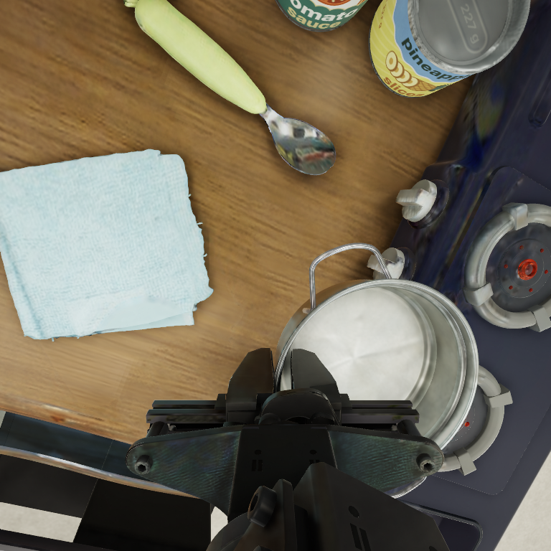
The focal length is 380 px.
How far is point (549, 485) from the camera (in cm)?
128.2
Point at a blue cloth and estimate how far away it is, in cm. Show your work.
Location: (127, 259)
Endpoints: (2, 259), (201, 233)
Apparent size = √((201 − 2)² + (259 − 233)²) = 201 px
Physical size ≈ 12.1 cm
Distance from the camera = focal length × physical size / apparent size = 380 × 12.1 / 201 = 22.9 cm
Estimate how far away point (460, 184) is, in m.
0.234
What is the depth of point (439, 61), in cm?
20.3
